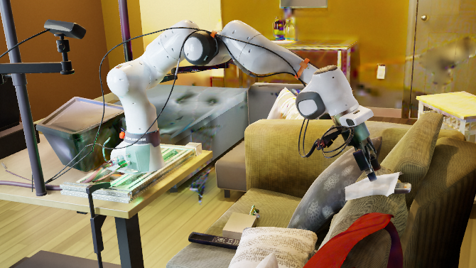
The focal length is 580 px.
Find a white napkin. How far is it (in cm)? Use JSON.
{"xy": [383, 183], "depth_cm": 170.4}
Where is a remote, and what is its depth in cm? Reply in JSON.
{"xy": [204, 237], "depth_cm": 224.4}
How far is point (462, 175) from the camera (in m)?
2.10
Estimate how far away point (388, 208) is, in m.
1.60
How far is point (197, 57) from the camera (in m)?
1.77
